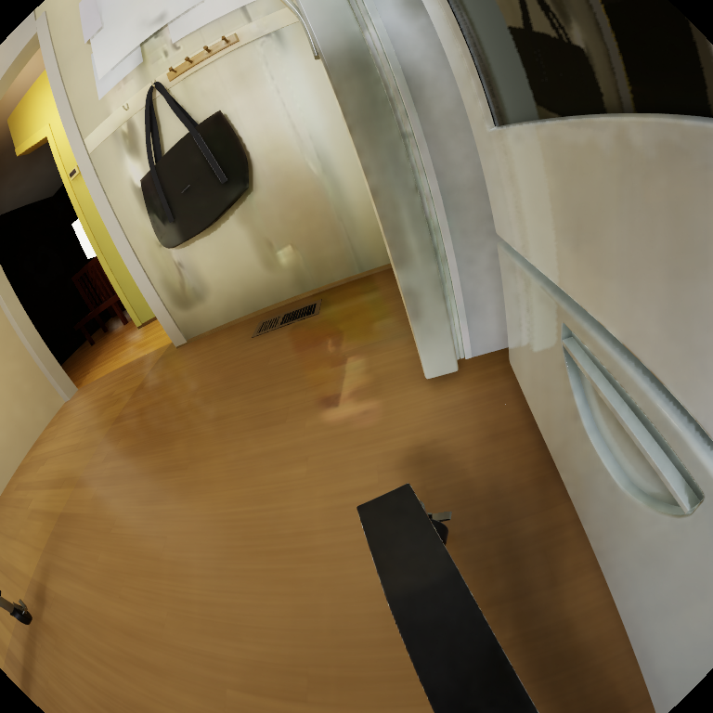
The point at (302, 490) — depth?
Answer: The point at (302, 490) lies at roughly 55.9 centimeters from the camera.
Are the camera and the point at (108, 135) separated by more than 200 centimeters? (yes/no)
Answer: No.
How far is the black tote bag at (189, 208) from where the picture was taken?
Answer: The black tote bag at (189, 208) appears at a camera distance of 109.0 centimeters.
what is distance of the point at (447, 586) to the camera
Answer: The camera is separated from the point at (447, 586) by 22.3 centimeters.
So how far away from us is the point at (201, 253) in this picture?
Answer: From the look of it, the point at (201, 253) is 126.4 centimeters from the camera.
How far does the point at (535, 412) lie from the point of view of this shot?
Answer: The camera's distance to the point at (535, 412) comes out to 40.2 centimeters.
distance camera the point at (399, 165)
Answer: The picture puts the point at (399, 165) at a depth of 42.7 centimeters.
